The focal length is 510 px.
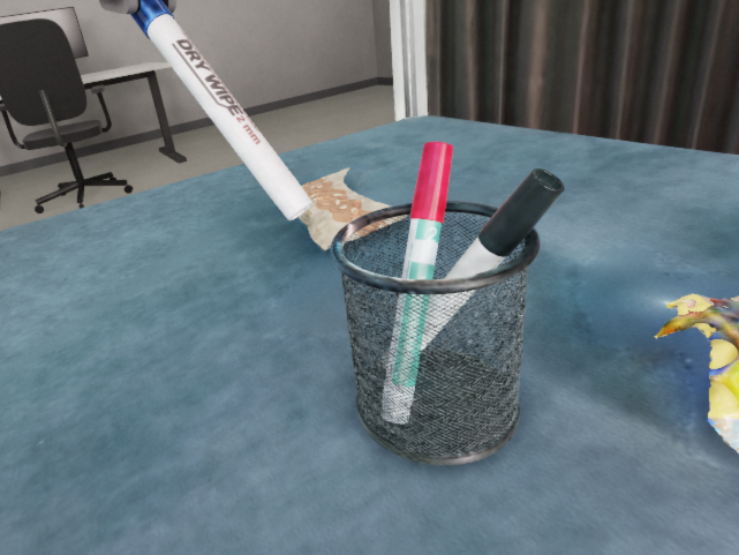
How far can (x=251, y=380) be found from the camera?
306mm

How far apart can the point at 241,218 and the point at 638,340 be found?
39.2 centimetres

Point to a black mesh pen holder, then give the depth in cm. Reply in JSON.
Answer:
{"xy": [421, 443], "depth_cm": 25.2}

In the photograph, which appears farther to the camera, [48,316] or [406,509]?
[48,316]

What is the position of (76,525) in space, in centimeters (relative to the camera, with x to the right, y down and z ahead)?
(-13.7, 11.6, 22.0)

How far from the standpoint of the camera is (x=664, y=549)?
0.208 m

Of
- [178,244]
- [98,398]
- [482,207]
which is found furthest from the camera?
[178,244]

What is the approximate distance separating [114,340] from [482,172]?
44.2 centimetres

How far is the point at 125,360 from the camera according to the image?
1.086ft

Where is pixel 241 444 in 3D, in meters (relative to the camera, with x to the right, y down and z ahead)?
(-0.068, 0.088, 0.260)

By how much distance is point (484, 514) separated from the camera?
0.729ft

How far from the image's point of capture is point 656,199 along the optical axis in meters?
0.498

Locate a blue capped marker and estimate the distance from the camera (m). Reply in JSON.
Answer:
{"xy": [280, 182], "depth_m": 0.225}

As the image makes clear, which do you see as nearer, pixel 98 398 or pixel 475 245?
pixel 475 245

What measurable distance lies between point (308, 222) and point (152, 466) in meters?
0.291

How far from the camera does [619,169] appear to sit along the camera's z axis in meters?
0.577

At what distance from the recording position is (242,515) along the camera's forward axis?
22.3 cm

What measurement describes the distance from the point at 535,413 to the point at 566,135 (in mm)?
536

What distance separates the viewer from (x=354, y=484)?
23.7 cm
